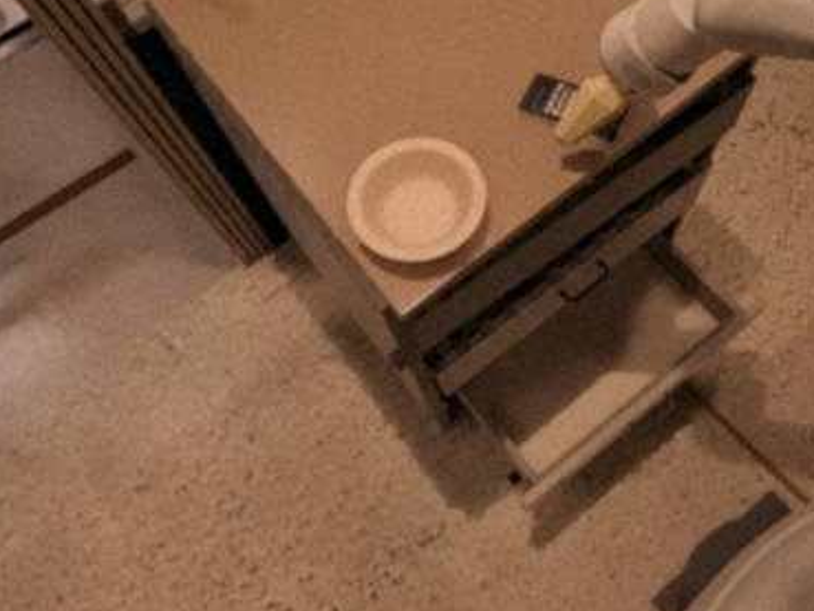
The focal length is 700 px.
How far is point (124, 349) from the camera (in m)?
1.769
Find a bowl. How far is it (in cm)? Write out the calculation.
Location: (437, 177)
Opposite edges: (346, 199), (484, 199)
Apparent span = 484 - 346 = 138 px
True span ≈ 15.8 cm
Depth = focal length × true span / apparent span = 700 × 15.8 / 138 = 80.1 cm
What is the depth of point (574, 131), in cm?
77.9
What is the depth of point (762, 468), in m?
1.502
